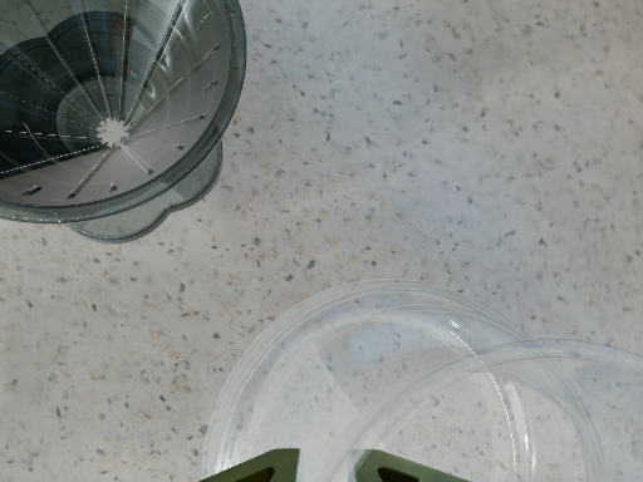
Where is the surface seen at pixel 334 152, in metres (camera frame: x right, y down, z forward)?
(0.006, -0.042, 0.243)

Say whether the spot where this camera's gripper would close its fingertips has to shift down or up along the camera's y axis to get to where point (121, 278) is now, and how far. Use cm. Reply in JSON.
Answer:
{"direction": "up", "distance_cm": 2.6}

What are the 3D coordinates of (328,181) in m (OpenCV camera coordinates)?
(0.003, -0.028, 0.240)

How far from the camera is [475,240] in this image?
0.826 ft

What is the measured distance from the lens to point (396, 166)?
0.248 metres

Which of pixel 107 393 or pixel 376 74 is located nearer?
pixel 107 393

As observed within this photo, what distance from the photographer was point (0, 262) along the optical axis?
0.683 ft

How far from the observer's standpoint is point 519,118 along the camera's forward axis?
10.44 inches

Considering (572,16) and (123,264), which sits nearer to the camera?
(123,264)

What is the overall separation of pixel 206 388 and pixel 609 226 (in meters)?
0.218

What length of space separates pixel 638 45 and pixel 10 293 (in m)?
0.340

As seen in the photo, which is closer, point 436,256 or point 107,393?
point 107,393

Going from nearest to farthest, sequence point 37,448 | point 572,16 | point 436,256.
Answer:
point 37,448 < point 436,256 < point 572,16

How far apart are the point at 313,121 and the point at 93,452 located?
171 millimetres

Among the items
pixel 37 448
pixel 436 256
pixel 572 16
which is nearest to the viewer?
pixel 37 448

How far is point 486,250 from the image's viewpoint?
0.252m

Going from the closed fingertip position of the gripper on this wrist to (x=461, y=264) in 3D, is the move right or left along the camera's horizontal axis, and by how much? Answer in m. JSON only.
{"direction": "right", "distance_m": 0.068}

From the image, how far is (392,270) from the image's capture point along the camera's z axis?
24.1cm

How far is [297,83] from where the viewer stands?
24.3 cm

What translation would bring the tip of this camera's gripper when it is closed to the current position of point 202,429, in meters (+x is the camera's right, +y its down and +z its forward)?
(-0.050, 0.038, 0.125)

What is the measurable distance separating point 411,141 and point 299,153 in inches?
2.22

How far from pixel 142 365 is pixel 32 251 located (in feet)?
0.215

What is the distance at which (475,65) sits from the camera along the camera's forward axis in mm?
264

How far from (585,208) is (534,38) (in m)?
0.095

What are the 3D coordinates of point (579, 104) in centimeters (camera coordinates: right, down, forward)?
(13.8, -7.3, 27.4)

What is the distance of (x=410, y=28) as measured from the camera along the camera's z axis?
10.18 inches

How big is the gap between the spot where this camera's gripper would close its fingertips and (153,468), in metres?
0.148
